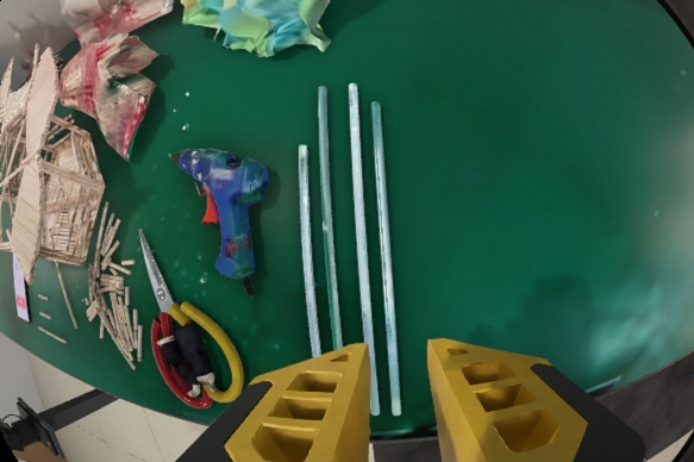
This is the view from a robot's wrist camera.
image from the wrist: is it up or down to get on the crumpled plastic bag at pixel column 104, row 89
Answer: up
To center the blue hot glue gun at pixel column 218, row 176 on the gripper's axis, what sideways and vertical motion is required? Round it.
Answer: left 14 cm / up 2 cm
How far forward along the gripper's pointing direction does the glue stick at pixel column 368, row 336 sit relative to the gripper's fingertips? Round it.
Answer: about 12 cm
In the gripper's own frame, what's the up/down move from the current aim to the spot at pixel column 100, row 61? Round it.
Answer: up 17 cm
Which way, and how far, should the hand shift sideways to be centered on the spot at pixel column 100, row 61? Round it.
Answer: left 34 cm
Lining up with the spot at pixel column 56, row 168 — what's the left/right and up/down move for the gripper? Round it.
Answer: left 36 cm / up 6 cm
What distance lies between the spot at pixel column 363, row 286 and the tips of the gripper? Round it.
Answer: about 15 cm
